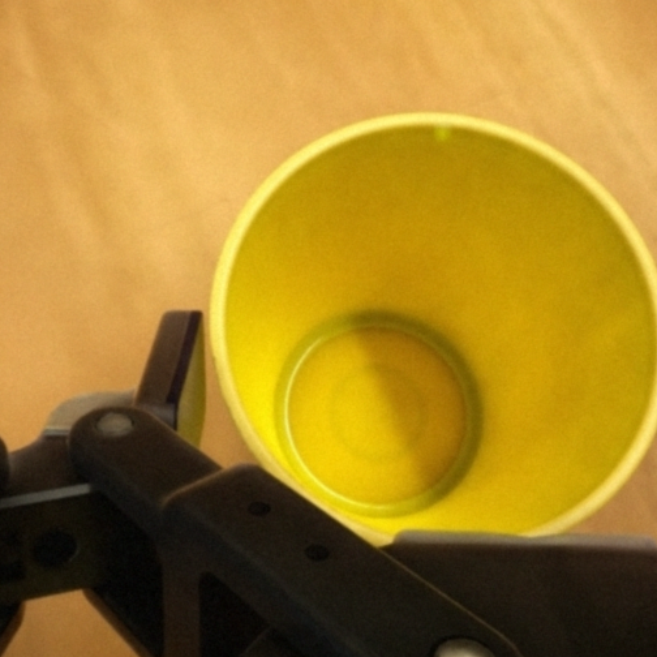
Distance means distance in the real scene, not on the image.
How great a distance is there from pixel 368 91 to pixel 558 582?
7.41 inches

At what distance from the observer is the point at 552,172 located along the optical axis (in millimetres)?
158

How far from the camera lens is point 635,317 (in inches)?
6.07

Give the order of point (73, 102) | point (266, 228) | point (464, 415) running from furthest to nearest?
point (73, 102) → point (464, 415) → point (266, 228)

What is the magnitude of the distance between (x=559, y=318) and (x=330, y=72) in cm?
11.5

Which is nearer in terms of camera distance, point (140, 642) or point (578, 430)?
point (140, 642)

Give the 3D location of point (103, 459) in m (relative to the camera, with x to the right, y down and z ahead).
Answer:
(-0.027, 0.016, 0.104)

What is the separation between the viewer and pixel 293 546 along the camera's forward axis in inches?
3.33

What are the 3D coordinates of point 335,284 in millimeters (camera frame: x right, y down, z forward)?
(2, -10, 206)

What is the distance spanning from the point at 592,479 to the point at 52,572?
86 millimetres

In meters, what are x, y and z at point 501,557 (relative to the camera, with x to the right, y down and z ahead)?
(0.019, 0.025, 0.095)

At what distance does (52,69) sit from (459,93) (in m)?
0.12

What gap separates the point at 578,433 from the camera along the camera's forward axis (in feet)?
0.54

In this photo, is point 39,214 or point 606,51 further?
point 606,51

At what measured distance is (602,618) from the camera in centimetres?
8.7

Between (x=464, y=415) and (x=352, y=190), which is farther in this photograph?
(x=464, y=415)

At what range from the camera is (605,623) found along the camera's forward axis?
86mm

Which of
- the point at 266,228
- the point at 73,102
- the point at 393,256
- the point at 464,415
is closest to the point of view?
the point at 266,228

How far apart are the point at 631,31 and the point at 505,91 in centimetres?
4.7

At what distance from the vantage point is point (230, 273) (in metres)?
0.14

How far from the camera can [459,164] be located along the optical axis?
0.544 ft

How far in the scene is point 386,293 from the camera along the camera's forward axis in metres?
0.22

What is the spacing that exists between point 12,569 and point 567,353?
0.378ft
